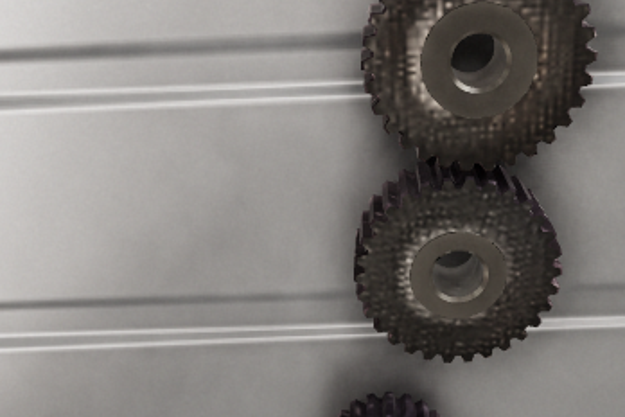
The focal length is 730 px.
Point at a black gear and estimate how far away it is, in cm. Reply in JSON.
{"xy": [484, 308], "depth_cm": 11.4}
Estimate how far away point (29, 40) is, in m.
0.110
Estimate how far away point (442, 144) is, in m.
0.105
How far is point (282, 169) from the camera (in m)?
0.118
